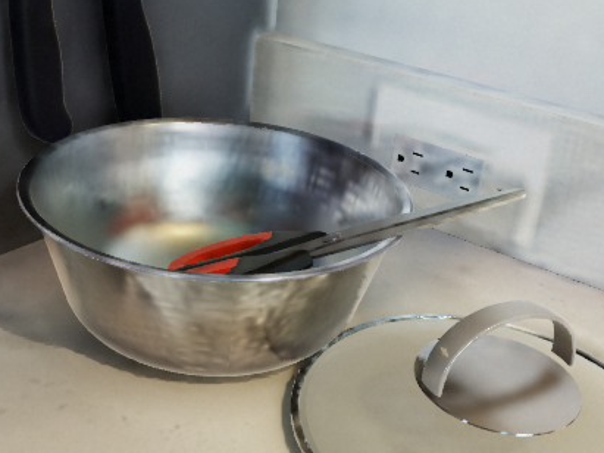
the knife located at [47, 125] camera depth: 18 inches
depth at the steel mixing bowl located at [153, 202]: 20 inches
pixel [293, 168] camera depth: 20 inches
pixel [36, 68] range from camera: 18 inches
